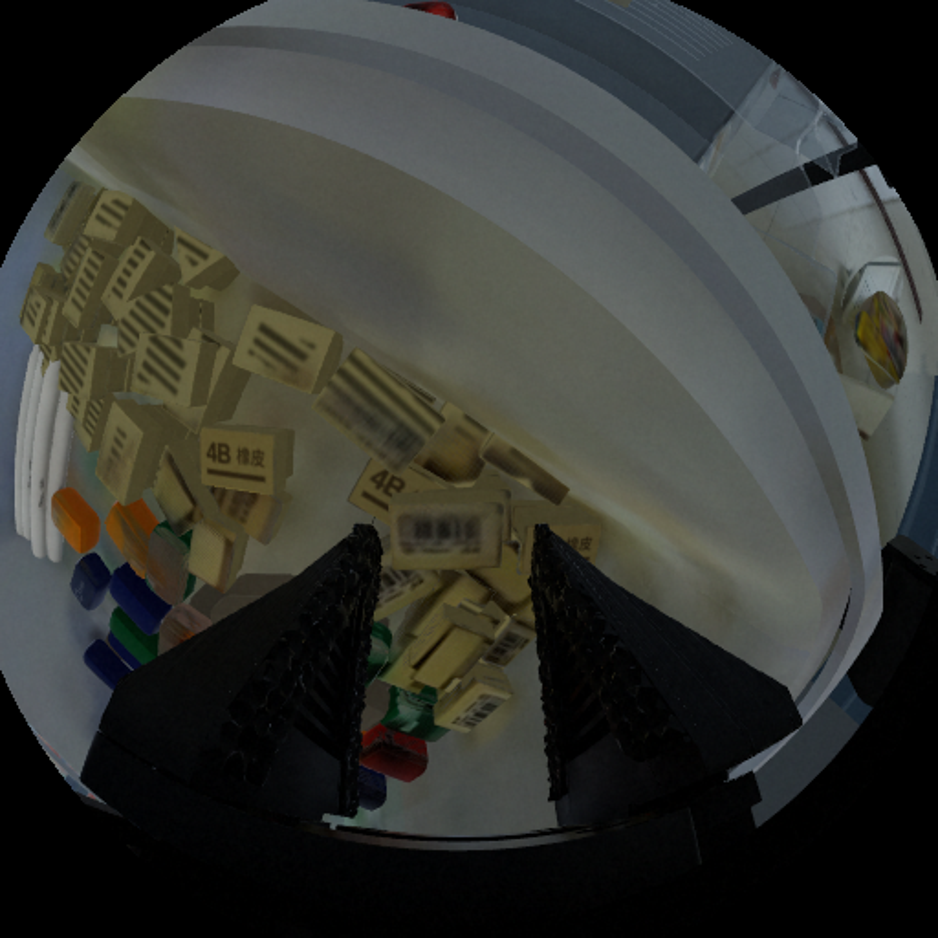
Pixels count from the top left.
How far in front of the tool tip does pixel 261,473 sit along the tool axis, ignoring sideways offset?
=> 1.5 cm
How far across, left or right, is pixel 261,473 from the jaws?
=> left by 6.4 cm
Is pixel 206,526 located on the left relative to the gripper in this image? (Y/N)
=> Y
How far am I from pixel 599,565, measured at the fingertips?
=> 5.7 cm
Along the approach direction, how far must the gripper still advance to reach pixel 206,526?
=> 0.9 cm
